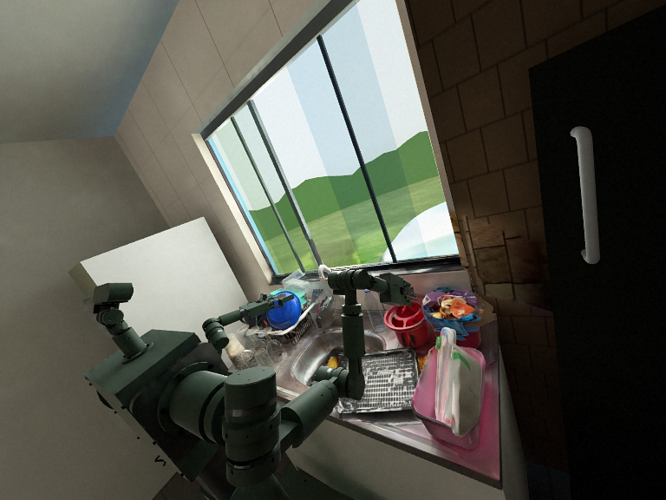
Please verify whether the lens is less than 76 centimeters from the clear drinking glass at x=275, y=347. (yes/no) -> no
Please verify whether the lens is less than 30 centimeters from the point at x=459, y=437. (yes/no) -> no
Please verify whether the lens is less than 95 centimeters from the white plastic bags at x=454, y=381. (yes/no) -> yes
Please verify whether the lens is less than 200 centimeters from the point at x=233, y=196. (yes/no) -> yes
Please verify whether the lens is less than 50 centimeters from the point at x=346, y=434. (yes/no) -> no
Please verify whether the lens is less than 80 centimeters from the point at x=648, y=236. (yes/no) -> yes
